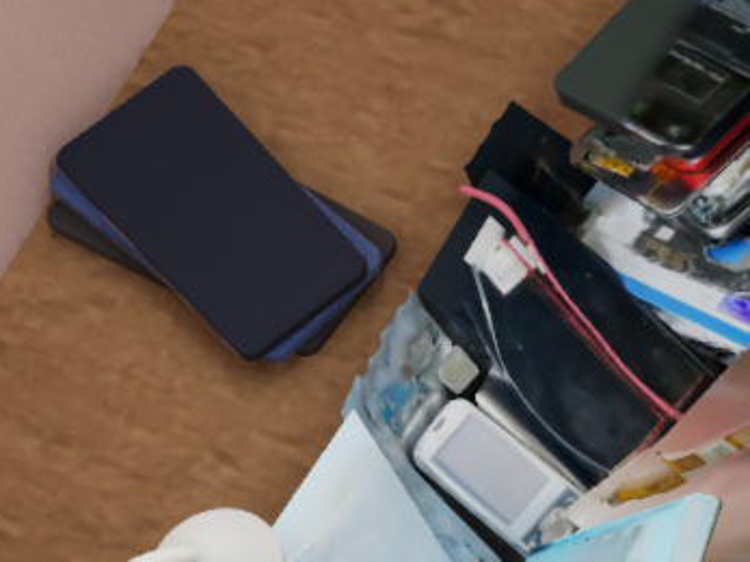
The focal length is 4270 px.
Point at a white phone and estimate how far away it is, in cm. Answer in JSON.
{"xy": [474, 474], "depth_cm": 184.7}
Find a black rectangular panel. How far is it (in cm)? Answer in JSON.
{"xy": [498, 290], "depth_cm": 186.7}
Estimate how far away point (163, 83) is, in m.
2.07
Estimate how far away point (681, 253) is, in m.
1.89
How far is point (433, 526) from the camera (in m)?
1.87
